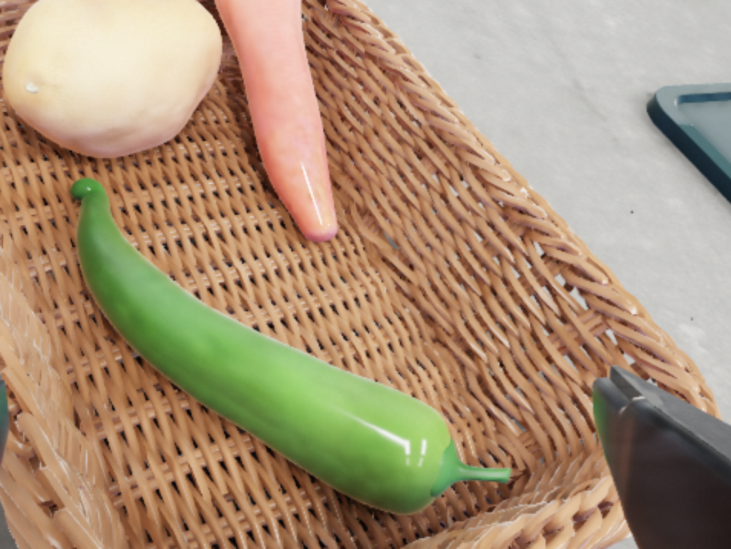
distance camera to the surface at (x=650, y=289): 40 cm
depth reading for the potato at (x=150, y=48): 30 cm
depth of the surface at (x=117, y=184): 33 cm
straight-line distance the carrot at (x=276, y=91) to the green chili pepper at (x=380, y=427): 14 cm
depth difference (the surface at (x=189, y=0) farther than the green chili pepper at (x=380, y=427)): 8 cm
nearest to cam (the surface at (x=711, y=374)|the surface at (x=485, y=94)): The surface at (x=711, y=374)
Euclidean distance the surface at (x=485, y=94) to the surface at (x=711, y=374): 18 cm
